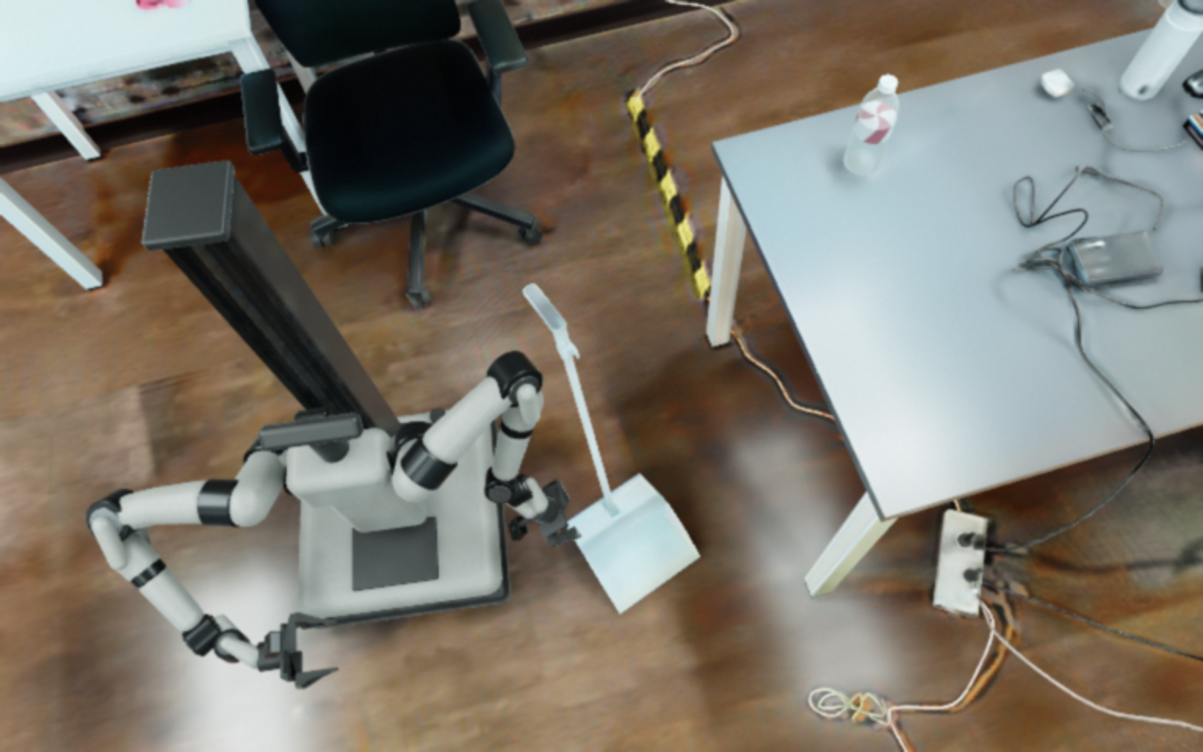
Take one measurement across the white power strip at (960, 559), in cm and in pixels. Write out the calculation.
Physical size ≈ 24.7 cm
Edge pixels: (955, 612), (965, 513)
Size in the image = sqrt((965 - 955)^2 + (612 - 513)^2) = 100 px
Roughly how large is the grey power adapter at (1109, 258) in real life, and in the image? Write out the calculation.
Physical size ≈ 14.1 cm
Edge pixels: (1073, 263), (1155, 253)
Size in the image = sqrt((1155 - 1073)^2 + (263 - 253)^2) = 83 px
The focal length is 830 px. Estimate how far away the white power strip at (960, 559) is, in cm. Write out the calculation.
Depth = focal length * physical size / size in the image = 830 * 24.7 / 100 = 205.0 cm
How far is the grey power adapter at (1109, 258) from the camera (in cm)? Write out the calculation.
Depth = focal length * physical size / size in the image = 830 * 14.1 / 83 = 141.0 cm
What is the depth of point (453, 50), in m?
2.235
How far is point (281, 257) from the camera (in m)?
1.310
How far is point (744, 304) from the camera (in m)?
2.418
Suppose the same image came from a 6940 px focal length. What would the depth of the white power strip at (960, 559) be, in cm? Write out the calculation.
Depth = focal length * physical size / size in the image = 6940 * 24.7 / 100 = 1714.2 cm
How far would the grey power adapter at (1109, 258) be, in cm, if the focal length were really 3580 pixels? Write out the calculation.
Depth = focal length * physical size / size in the image = 3580 * 14.1 / 83 = 608.2 cm
